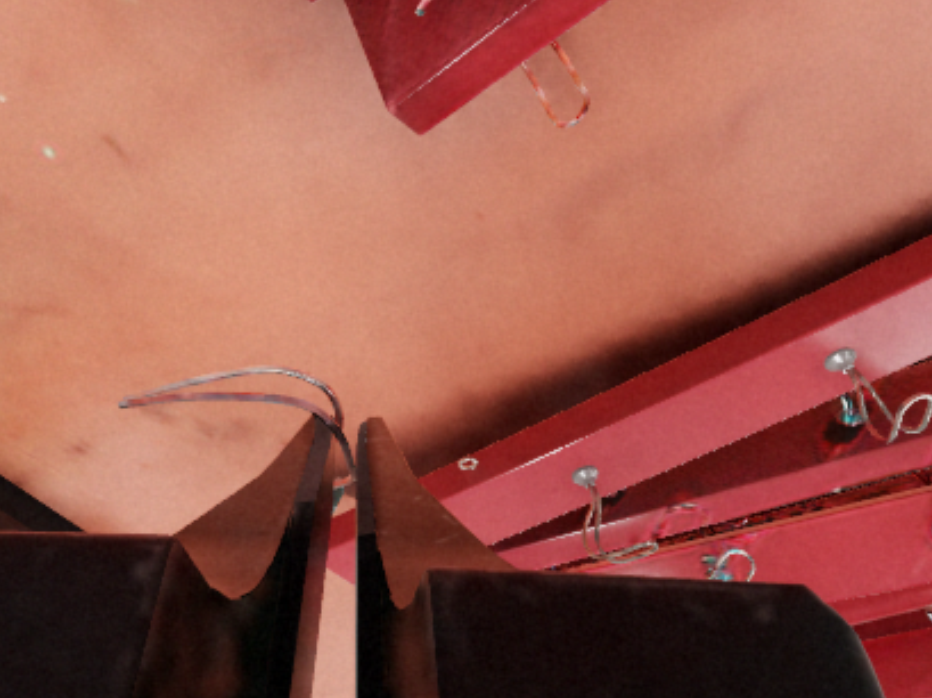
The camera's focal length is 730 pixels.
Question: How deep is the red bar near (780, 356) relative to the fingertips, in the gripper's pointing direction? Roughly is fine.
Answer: 7 centimeters.

